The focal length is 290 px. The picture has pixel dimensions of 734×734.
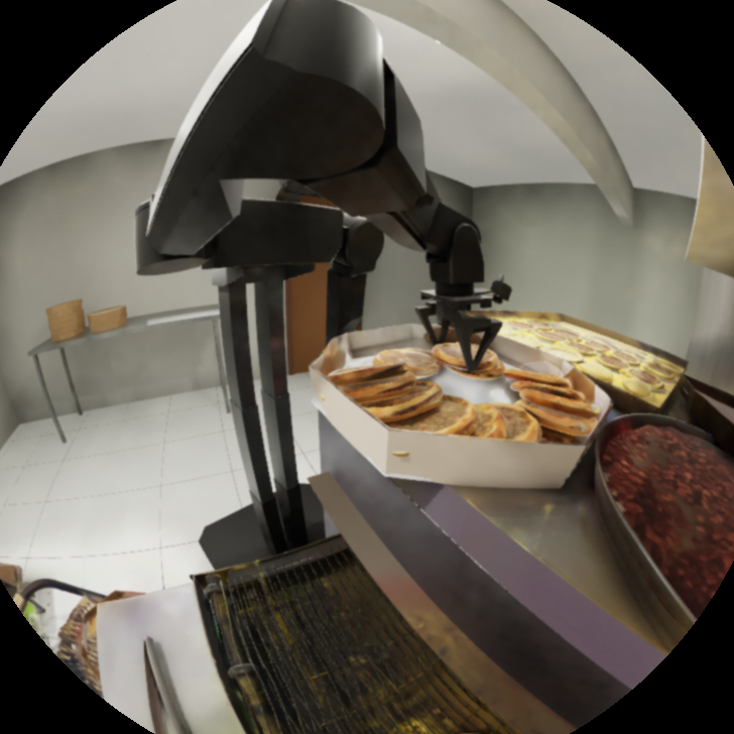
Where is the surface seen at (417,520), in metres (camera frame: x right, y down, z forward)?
(0.050, 0.148, 0.247)

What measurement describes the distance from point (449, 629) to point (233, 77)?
451 millimetres

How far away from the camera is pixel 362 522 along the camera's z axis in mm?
350

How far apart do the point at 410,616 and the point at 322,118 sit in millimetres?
408

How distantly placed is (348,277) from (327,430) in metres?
0.373

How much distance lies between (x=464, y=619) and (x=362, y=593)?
195mm

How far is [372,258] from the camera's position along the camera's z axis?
2.074ft

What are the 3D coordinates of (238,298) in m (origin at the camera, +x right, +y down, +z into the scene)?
(-0.268, -0.144, 0.548)

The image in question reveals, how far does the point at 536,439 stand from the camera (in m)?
0.208

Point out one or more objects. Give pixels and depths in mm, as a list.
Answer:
- round meat pastry (446, 355): 411 mm
- baked pastry (340, 377): 304 mm

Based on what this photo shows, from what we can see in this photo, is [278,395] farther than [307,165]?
Yes

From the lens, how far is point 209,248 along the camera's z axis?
0.375m

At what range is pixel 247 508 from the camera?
43.16 inches

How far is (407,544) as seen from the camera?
26.9cm

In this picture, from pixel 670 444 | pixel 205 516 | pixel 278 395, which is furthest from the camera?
pixel 205 516

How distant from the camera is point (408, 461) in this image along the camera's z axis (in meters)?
0.207

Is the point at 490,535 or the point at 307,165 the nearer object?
the point at 307,165

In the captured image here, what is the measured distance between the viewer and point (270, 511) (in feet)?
2.524
